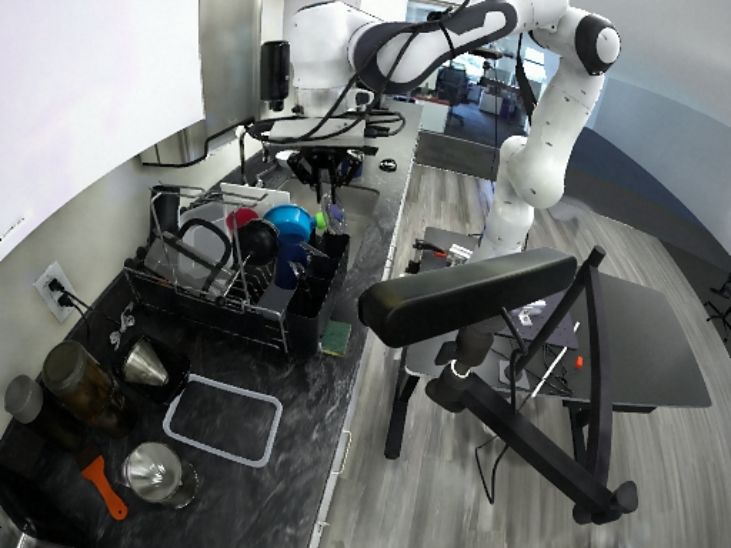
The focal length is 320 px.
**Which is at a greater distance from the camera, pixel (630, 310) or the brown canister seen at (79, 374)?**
Pixel (630, 310).

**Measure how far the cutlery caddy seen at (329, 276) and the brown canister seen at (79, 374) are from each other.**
~521 mm.

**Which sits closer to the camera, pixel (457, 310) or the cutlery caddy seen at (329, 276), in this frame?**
Pixel (457, 310).

